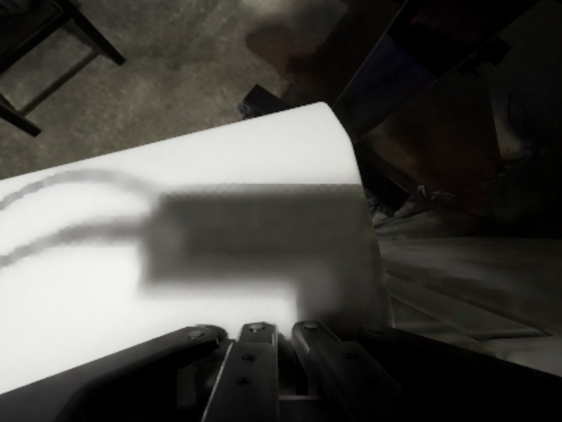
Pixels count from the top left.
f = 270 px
How far is point <278, 73> from me, looking through this camera? -> 39.9 inches
checking depth order, point <66, 177> or point <196, 70> nearer the camera? -> Point <66, 177>
how far is point <278, 73> from point <66, 177> in real life -> 40.4 inches
Determine the additional camera distance of point <468, 208> over point <480, 315>. -> 33.3 inches
hey which is further back, point <64, 337> or point <208, 8> -> Point <208, 8>
For the log: distance between point <480, 315> and point <196, 70>? -> 42.8 inches
Roughly how far is point <64, 337> from point <208, 8> in the actual scene? -> 49.9 inches
